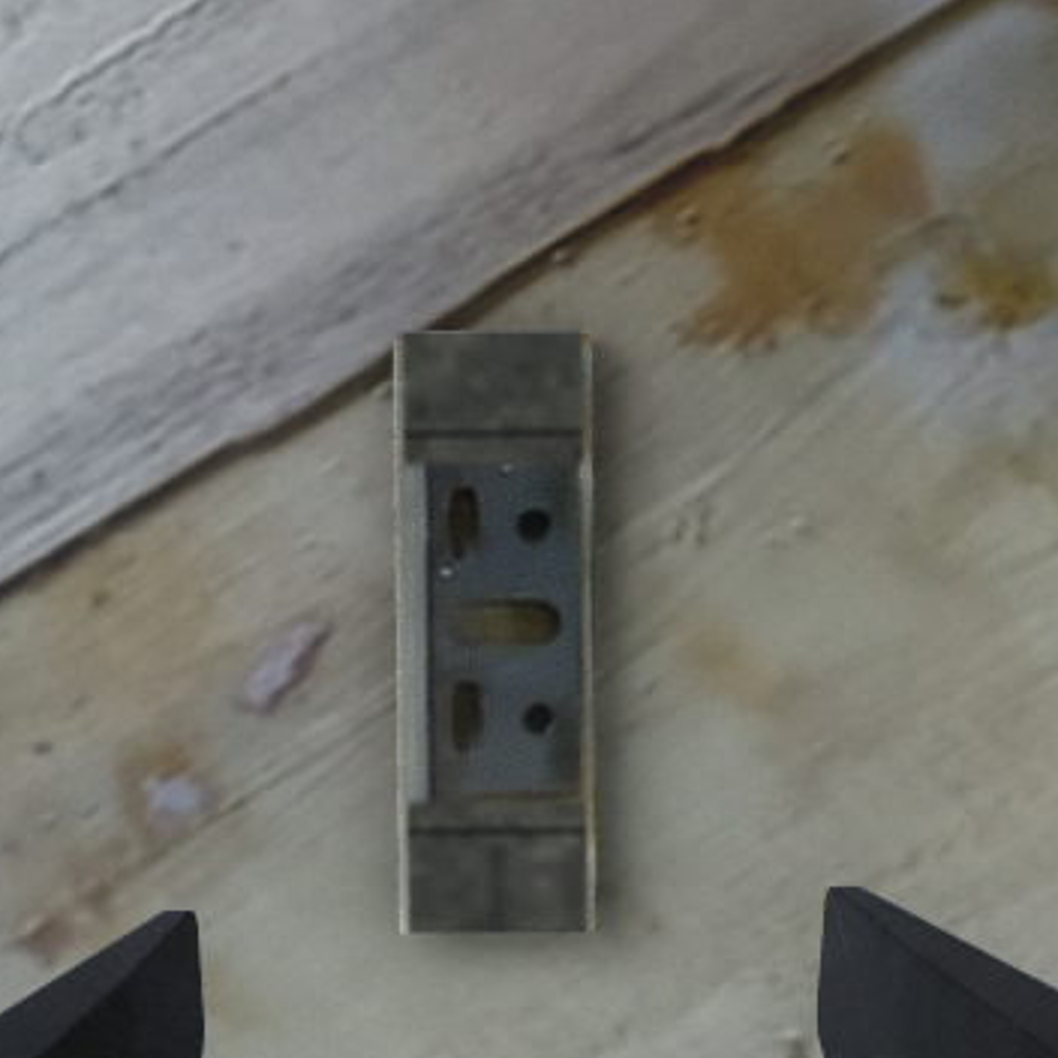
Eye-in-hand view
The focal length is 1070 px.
Estimate the actual length of the grey metal plate.

0.081 metres or so.

Estimate the grey metal plate's real width, not how big it looks in the image.

Maybe 0.027 metres.

